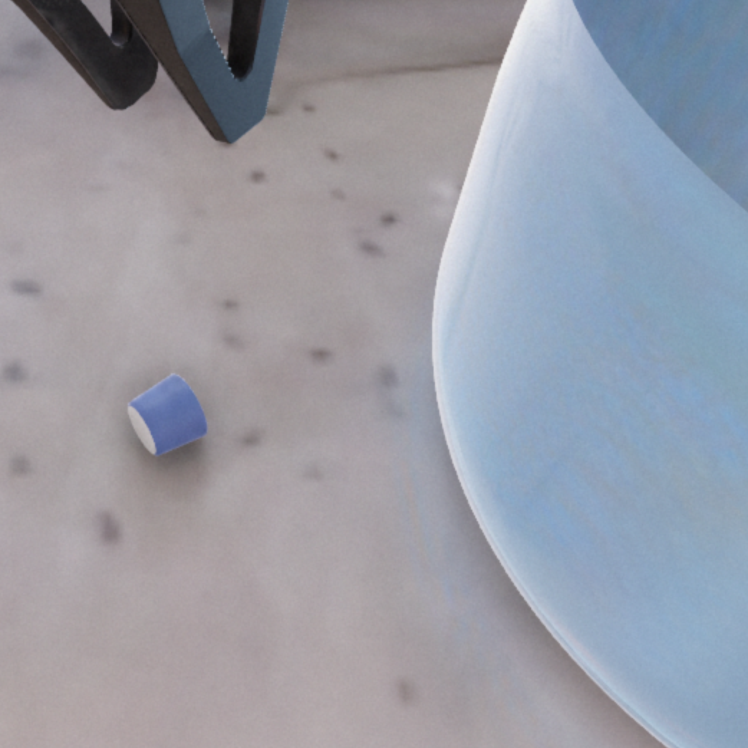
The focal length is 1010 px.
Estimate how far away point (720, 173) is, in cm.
15.3
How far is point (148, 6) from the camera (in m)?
0.19
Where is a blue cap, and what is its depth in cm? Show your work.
Pixel: (165, 408)
Edges: (152, 387), (181, 446)
Span in the image = √((181 - 152)² + (446 - 387)²) = 66 px
Physical span ≈ 1.8 cm
Depth = focal length × physical span / span in the image = 1010 × 1.8 / 66 = 27.5 cm
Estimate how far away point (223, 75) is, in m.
0.21
